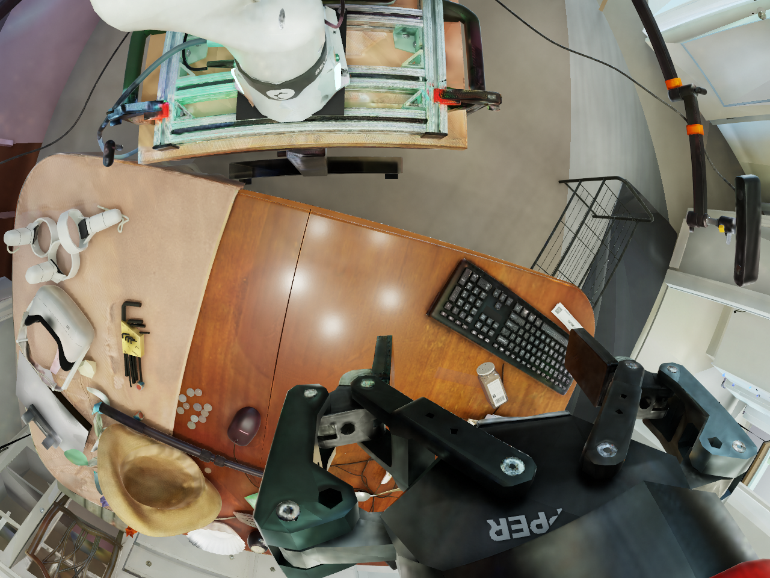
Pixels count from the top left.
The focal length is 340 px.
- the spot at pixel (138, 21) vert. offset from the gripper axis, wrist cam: 21.3 centimetres up
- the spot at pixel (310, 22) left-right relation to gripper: Left
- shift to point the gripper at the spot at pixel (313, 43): 13.2 centimetres to the left, 22.9 centimetres up
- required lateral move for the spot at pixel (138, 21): Left
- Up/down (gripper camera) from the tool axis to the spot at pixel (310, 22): Up
